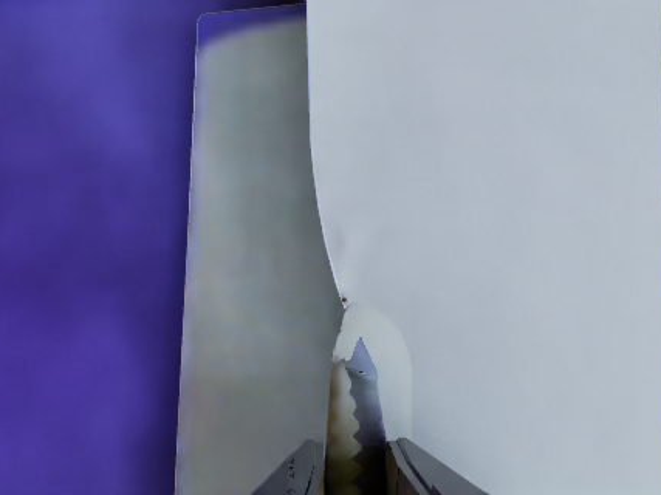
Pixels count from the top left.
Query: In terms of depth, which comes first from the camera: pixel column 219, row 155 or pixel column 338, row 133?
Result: Pretty sure it's pixel column 338, row 133.
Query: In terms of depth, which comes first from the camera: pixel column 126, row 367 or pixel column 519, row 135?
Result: Pretty sure it's pixel column 519, row 135.
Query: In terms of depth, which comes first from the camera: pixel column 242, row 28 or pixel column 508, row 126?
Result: Pretty sure it's pixel column 508, row 126.
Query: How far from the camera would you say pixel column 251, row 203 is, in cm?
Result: Estimated at 17.0 cm.
